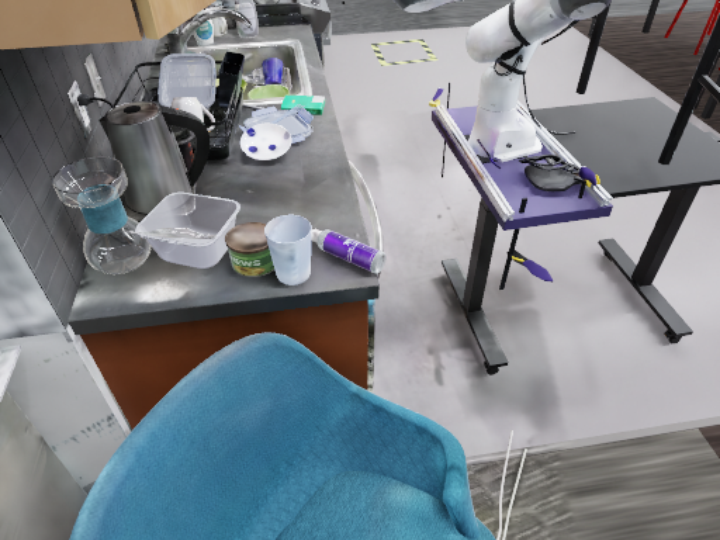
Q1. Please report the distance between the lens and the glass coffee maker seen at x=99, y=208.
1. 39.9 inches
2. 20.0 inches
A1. 1. 39.9 inches

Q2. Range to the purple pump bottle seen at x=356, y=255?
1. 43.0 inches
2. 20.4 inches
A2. 1. 43.0 inches

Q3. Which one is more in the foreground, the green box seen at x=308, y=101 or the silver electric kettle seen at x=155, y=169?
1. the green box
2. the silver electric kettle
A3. 2. the silver electric kettle

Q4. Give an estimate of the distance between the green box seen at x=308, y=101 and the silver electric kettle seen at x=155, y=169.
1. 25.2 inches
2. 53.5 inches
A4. 1. 25.2 inches

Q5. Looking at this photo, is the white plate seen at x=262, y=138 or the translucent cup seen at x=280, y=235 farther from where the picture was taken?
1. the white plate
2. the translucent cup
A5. 1. the white plate

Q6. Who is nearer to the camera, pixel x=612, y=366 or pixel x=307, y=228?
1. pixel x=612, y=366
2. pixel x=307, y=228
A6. 2. pixel x=307, y=228

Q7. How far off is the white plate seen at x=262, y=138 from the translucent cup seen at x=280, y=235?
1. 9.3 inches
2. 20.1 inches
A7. 2. 20.1 inches

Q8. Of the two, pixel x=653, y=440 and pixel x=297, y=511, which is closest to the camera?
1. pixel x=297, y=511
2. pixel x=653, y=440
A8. 1. pixel x=297, y=511

